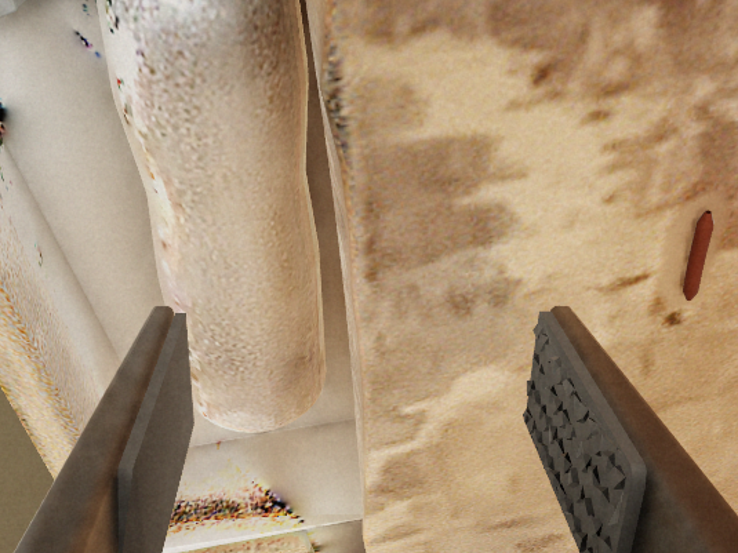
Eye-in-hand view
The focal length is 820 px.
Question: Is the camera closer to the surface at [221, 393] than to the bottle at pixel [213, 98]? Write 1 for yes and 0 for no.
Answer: 0

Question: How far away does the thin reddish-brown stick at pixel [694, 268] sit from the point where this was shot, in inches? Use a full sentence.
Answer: The estimated depth of the thin reddish-brown stick at pixel [694, 268] from the camera is 9.3 in.

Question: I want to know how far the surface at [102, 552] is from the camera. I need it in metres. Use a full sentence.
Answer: The camera sees the surface at [102, 552] at a depth of 0.098 m.

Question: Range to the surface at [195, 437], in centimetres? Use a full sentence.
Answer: The z-distance from the camera to the surface at [195, 437] is 39.9 cm.

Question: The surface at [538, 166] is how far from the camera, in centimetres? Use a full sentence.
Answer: In this image, the depth of the surface at [538, 166] is roughly 20.7 cm.

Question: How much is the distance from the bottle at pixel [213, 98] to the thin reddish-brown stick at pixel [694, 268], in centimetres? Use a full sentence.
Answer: A straight line from the bottle at pixel [213, 98] to the thin reddish-brown stick at pixel [694, 268] would be 14.1 cm long.

